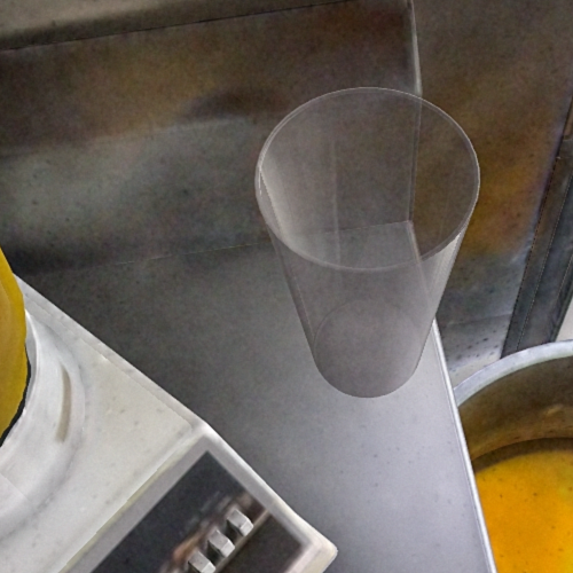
1. Let me know whether the clear plastic cup near (395, 190) is farther from the camera than 30 inches. True or false?
False
2. What distance separates point (236, 366) from the camera? Use a full sentence.
The camera depth at point (236, 366) is 21.3 inches.
3. How far is point (99, 107) from where the picture was taken? Use a full sentence.
The depth of point (99, 107) is 18.6 inches.
4. how far apart point (329, 81) and the clear plastic cup near (395, 190)
Use a full sentence.
Measured point to point, point (329, 81) and the clear plastic cup near (395, 190) are 2.5 inches apart.
